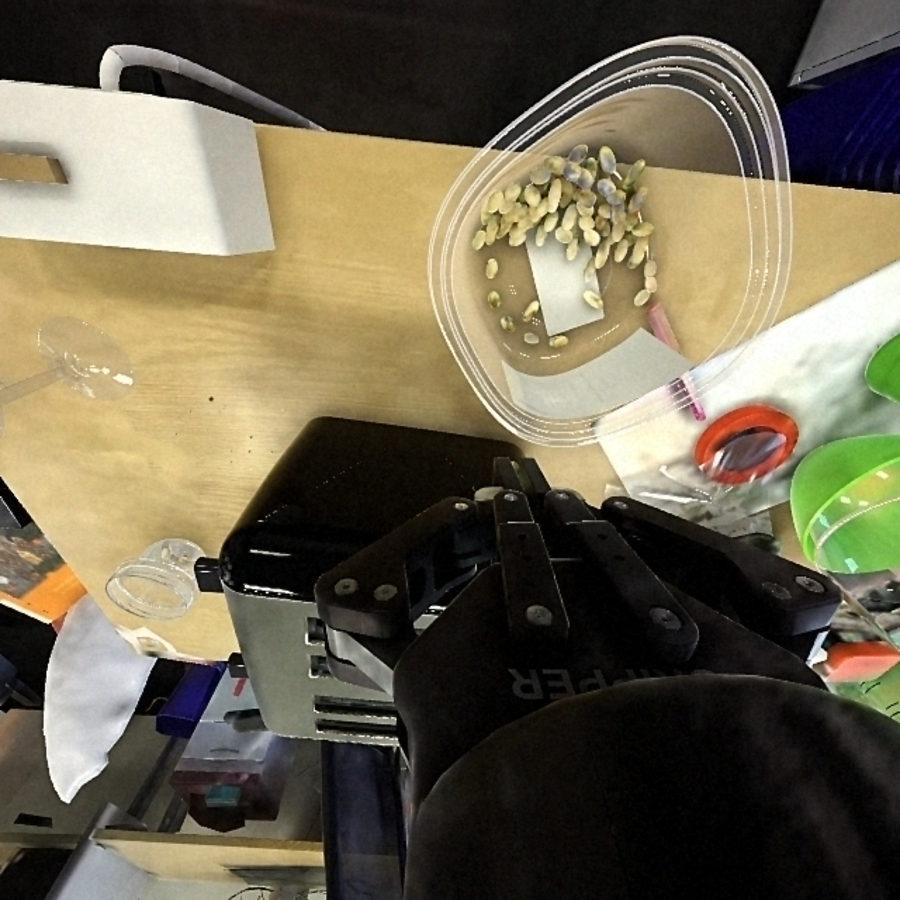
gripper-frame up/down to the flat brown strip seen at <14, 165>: 14.9 cm up
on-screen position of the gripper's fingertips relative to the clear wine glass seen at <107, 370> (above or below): below
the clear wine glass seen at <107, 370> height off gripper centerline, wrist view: 2.1 cm up
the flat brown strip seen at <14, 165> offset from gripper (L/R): 27.5 cm to the left
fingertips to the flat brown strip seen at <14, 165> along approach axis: 9.2 cm
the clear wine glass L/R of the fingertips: left
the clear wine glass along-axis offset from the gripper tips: 18.0 cm
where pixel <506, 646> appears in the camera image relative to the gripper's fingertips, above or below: below
